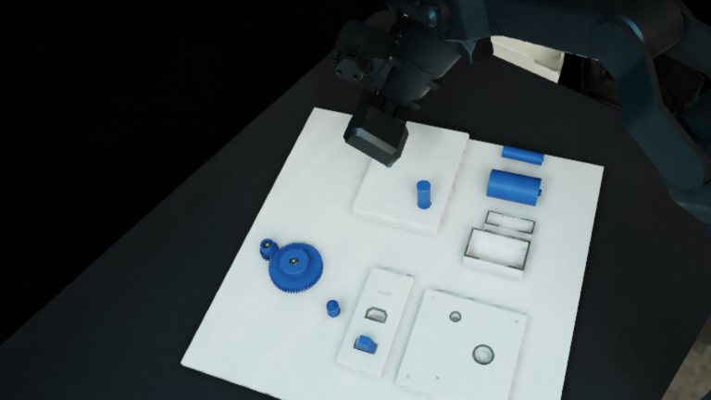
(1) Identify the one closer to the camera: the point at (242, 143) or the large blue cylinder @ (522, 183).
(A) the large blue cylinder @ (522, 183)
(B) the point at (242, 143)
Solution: (A)
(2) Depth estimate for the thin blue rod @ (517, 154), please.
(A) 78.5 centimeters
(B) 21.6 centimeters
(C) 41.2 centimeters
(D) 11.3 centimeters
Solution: (A)
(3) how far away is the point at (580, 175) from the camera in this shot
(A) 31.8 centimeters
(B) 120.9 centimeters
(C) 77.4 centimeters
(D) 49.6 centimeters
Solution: (C)
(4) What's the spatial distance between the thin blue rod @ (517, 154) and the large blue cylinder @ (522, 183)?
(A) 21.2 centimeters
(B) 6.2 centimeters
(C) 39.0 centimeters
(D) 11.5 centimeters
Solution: (B)
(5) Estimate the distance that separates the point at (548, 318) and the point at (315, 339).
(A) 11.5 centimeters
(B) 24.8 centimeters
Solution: (B)
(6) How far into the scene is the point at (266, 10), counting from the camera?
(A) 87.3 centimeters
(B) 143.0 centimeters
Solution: (B)
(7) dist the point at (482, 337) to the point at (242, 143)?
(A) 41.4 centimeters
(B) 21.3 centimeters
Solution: (A)
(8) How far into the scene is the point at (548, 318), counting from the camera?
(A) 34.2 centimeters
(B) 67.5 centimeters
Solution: (B)
